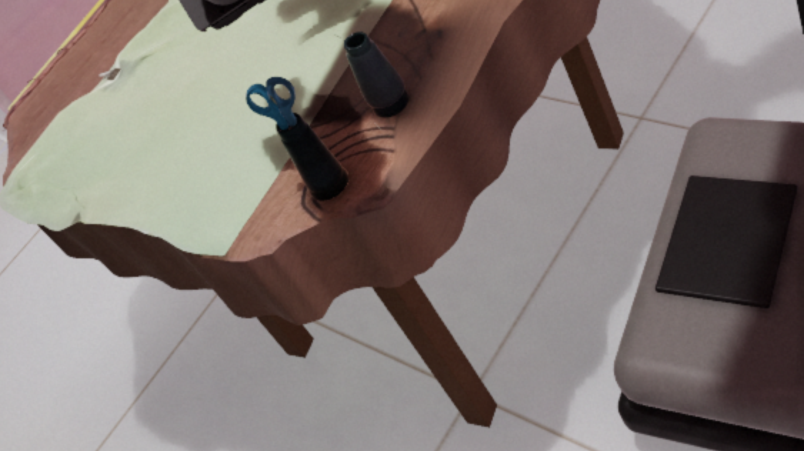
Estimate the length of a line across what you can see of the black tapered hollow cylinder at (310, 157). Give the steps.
Physical size ≈ 3.9 cm
Opposite edges: (295, 167), (326, 147)
Apparent size = √((326 - 295)² + (167 - 147)²) = 37 px
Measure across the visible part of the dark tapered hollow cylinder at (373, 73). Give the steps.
Physical size ≈ 4.2 cm
Opposite edges: (357, 82), (391, 65)
Apparent size = √((391 - 357)² + (82 - 65)²) = 38 px
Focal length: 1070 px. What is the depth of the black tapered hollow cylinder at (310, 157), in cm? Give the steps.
Depth = focal length · physical size / apparent size = 1070 · 3.9 / 37 = 112.8 cm
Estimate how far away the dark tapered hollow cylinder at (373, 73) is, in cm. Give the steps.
Depth = focal length · physical size / apparent size = 1070 · 4.2 / 38 = 118.3 cm
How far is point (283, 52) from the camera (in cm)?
138.3
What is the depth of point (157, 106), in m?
1.42
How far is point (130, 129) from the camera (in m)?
1.41
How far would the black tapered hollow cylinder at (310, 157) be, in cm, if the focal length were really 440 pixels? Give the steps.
Depth = focal length · physical size / apparent size = 440 · 3.9 / 37 = 46.4 cm
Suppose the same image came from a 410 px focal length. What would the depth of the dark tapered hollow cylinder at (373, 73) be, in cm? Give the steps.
Depth = focal length · physical size / apparent size = 410 · 4.2 / 38 = 45.3 cm
